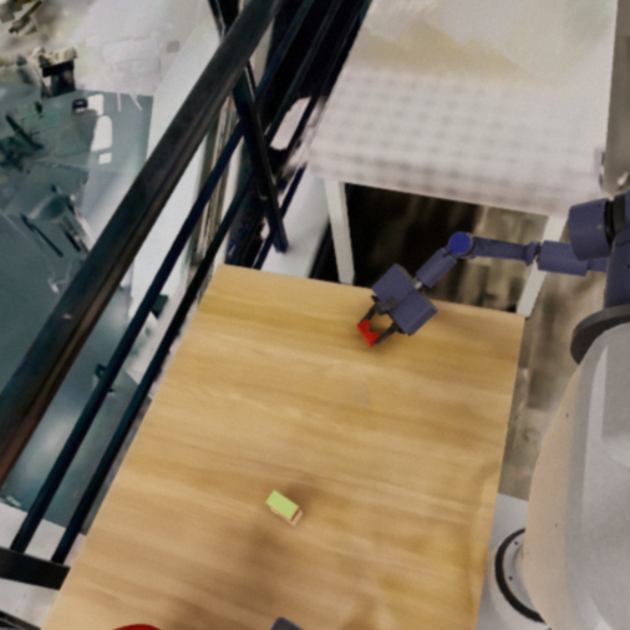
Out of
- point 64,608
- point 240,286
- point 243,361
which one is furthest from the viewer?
point 240,286

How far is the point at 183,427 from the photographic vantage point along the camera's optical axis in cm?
128.2

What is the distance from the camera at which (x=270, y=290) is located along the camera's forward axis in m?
1.469

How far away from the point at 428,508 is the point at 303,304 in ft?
1.929

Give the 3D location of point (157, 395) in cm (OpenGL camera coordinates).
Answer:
(-38.7, -19.8, -133.9)

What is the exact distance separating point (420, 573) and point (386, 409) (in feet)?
1.138

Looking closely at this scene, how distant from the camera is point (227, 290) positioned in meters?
1.487

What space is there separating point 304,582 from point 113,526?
435 mm

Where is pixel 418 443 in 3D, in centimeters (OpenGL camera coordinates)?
(22.5, -28.0, -119.2)

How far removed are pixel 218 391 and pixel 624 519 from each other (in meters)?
0.984

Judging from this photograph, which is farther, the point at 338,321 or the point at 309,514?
the point at 338,321

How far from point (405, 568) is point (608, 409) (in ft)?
2.605

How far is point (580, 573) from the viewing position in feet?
1.509

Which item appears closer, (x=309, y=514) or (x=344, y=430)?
(x=309, y=514)

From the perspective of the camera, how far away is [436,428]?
1.206m

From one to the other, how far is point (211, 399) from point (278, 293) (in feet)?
1.097

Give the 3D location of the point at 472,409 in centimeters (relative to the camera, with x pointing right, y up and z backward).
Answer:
(34.7, -20.9, -122.0)

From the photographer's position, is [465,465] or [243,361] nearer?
[465,465]

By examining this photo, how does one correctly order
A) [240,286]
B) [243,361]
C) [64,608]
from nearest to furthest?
[64,608] < [243,361] < [240,286]

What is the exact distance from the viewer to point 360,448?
120.2 cm

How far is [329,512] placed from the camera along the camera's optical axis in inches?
44.72

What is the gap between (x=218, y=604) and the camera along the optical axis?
106.5 cm

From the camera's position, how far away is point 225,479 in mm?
1201
